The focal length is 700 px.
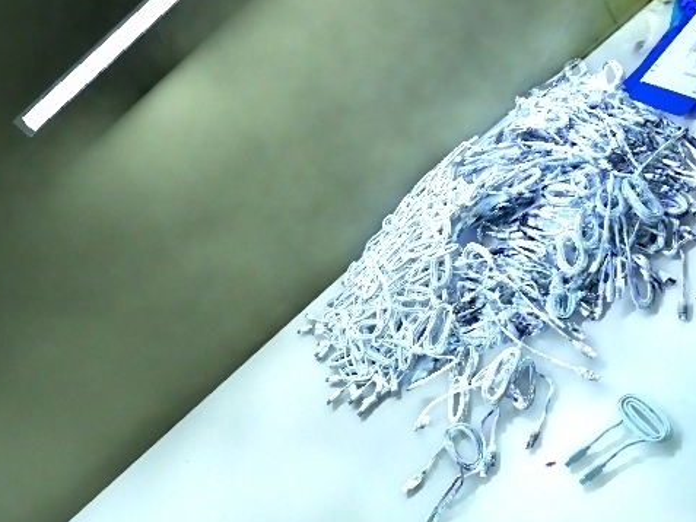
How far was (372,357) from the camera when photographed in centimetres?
111.0

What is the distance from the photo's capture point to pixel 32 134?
3.306 feet

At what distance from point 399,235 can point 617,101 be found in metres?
0.397

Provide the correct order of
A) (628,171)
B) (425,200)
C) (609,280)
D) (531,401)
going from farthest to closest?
(425,200)
(628,171)
(609,280)
(531,401)

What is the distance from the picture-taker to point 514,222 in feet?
3.722

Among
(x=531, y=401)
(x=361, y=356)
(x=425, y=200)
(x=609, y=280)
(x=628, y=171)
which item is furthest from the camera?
(x=425, y=200)

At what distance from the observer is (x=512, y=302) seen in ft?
3.283

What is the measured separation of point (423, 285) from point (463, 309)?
0.289 feet

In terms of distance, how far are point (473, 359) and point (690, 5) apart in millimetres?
643

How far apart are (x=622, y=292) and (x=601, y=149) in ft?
0.814

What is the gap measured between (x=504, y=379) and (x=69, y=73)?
74.8 centimetres

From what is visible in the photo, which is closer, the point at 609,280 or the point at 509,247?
the point at 609,280

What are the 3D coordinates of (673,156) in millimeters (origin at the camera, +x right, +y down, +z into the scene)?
(442, -146, 1010)

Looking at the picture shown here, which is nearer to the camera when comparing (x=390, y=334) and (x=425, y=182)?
(x=390, y=334)

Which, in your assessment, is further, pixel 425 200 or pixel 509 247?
pixel 425 200

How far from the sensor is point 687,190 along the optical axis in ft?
3.219

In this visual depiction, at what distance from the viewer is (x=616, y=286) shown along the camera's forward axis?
0.917m

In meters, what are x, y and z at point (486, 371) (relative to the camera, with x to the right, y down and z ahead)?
(0.179, 0.142, 0.962)

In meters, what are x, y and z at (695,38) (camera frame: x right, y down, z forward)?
(0.499, -0.326, 1.058)

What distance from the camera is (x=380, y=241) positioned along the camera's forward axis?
125.3 centimetres

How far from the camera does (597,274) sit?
947mm

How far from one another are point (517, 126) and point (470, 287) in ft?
1.057

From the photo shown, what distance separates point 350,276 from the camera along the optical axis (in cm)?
126.0
